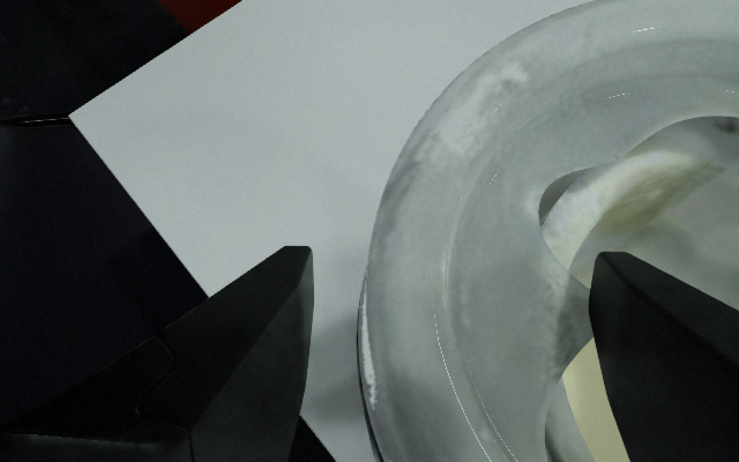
<question>Can you tell how far the spot at (396, 116) is from the camera? Report lengths in m. Roughly is fine. Answer in JSON.</question>
<answer>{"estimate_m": 0.36}</answer>
<question>If I drew a straight line from the spot at (482, 110) to the spot at (456, 418), how long would it be? Report lengths in m. Roughly is fine. Answer in JSON.</question>
<answer>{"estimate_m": 0.05}</answer>
<question>What's the range from the camera to the spot at (388, 181)? Report lengths in m. Roughly is fine. Answer in JSON.</question>
<answer>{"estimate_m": 0.11}</answer>
<question>At what distance from the camera does the spot at (606, 364) appear? Report lengths in m. Roughly is fine. Answer in JSON.</question>
<answer>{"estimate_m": 0.10}</answer>
<question>Figure out whether the spot at (155, 281) or the spot at (482, 110) is nearer the camera. Answer in JSON.</question>
<answer>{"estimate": "spot at (482, 110)"}</answer>
<question>What's the camera depth reading for the spot at (274, 39)? Report lengths in m. Roughly is fine. Answer in JSON.</question>
<answer>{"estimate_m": 0.37}</answer>
